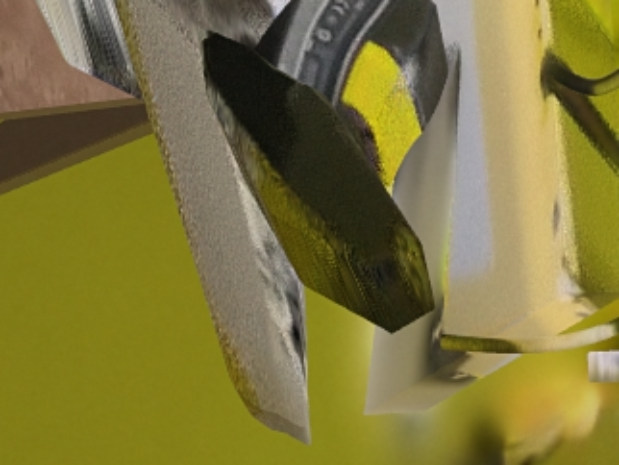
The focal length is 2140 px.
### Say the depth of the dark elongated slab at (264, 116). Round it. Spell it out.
eighty-six centimetres

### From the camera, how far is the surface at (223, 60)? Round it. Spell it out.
eighty-five centimetres

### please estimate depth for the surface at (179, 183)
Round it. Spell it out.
eighty-nine centimetres

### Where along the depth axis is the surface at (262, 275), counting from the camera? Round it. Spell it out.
ninety-two centimetres

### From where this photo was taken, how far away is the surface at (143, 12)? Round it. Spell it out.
eighty-six centimetres

